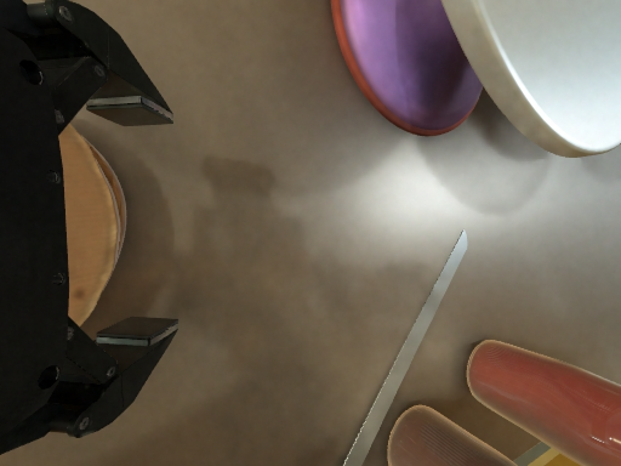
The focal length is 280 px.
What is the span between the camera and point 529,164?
399 millimetres

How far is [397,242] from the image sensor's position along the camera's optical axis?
0.286m

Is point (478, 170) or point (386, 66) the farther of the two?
point (478, 170)

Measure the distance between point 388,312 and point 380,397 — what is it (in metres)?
0.084

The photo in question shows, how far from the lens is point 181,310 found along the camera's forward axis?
0.194 meters

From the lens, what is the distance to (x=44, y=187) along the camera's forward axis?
6.5 centimetres

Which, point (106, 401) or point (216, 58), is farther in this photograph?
point (216, 58)

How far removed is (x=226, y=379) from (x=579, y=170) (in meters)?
0.622

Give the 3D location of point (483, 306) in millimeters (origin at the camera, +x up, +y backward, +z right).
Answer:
(-95, -359, 223)

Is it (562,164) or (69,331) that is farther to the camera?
(562,164)

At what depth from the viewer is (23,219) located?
6.1 cm

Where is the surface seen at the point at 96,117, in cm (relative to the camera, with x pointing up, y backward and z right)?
(7.0, -16.9, -13.0)

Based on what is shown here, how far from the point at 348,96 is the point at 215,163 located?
0.449 feet

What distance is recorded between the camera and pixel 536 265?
1.371 ft

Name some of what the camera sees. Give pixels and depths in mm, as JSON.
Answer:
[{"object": "bread knife", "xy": [398, 376], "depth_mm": 289}]

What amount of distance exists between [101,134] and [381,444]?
1.184ft

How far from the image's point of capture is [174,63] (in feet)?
0.614

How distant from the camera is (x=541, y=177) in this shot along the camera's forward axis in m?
0.416
